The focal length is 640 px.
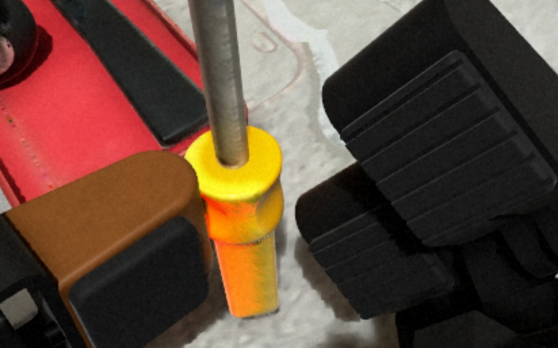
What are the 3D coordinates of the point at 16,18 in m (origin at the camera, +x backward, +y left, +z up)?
(-0.194, 0.079, 0.047)

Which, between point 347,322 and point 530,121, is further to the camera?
point 347,322

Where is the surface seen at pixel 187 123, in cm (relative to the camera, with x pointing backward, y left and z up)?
(-19.1, 2.7, 1.5)

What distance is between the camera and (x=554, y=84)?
0.08 meters

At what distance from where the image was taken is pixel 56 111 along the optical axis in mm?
202

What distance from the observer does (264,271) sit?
13.3 centimetres

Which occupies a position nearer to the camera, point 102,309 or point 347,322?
point 102,309

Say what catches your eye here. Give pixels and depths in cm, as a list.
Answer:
- yellow screwdriver (224, 176): 10.7 cm
- slim knife (174, 117): 19.2 cm

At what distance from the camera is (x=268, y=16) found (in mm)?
229

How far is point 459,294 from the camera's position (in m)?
0.11

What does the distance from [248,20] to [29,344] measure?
0.478 feet

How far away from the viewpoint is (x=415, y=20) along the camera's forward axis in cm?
7.7

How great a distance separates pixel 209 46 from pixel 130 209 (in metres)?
0.03

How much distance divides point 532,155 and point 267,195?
50mm

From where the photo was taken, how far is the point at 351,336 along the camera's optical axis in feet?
0.53

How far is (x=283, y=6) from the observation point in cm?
23.3

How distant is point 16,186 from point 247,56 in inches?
3.33
